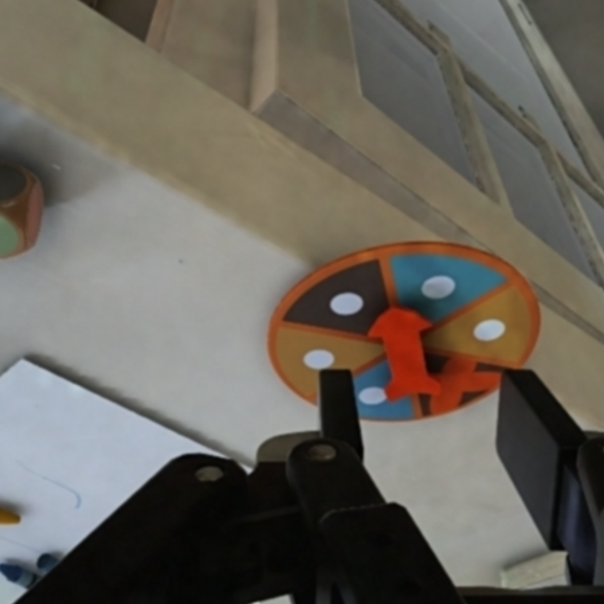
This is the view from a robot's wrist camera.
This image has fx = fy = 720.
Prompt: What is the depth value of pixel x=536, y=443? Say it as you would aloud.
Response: One hundred forty-one millimetres

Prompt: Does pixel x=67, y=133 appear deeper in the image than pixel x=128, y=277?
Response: No

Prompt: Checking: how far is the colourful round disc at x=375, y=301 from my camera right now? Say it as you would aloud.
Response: Two hundred forty millimetres

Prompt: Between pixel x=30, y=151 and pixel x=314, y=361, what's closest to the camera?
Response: Pixel x=30, y=151

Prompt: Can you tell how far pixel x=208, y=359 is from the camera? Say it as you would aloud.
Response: Two hundred sixty-five millimetres

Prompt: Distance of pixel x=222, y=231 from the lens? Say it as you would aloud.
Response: Two hundred twenty millimetres

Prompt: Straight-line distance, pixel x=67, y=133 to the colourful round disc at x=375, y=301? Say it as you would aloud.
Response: One hundred nine millimetres

